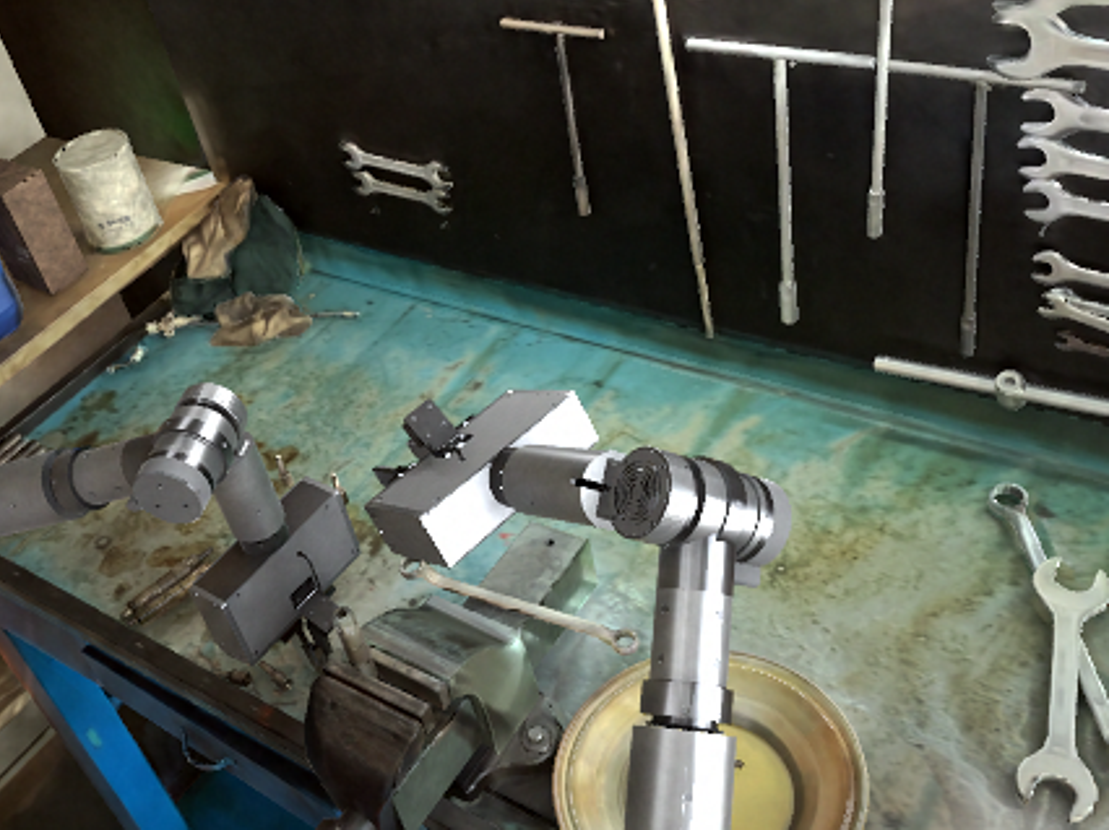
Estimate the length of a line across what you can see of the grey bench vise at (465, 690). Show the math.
Real size ≈ 18.5 cm
Edges: (425, 601), (518, 808)
Size in pixels = √((518 − 425)² + (808 − 601)²) = 227 px
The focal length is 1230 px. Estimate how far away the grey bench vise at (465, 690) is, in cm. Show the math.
Depth = focal length × real size ÷ size in pixels = 1230 × 18.5 ÷ 227 = 100.2 cm
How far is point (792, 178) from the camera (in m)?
1.15
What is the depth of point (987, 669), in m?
1.02
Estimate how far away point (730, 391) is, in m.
1.34
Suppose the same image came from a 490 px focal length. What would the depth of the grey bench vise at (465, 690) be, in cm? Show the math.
Depth = focal length × real size ÷ size in pixels = 490 × 18.5 ÷ 227 = 39.9 cm
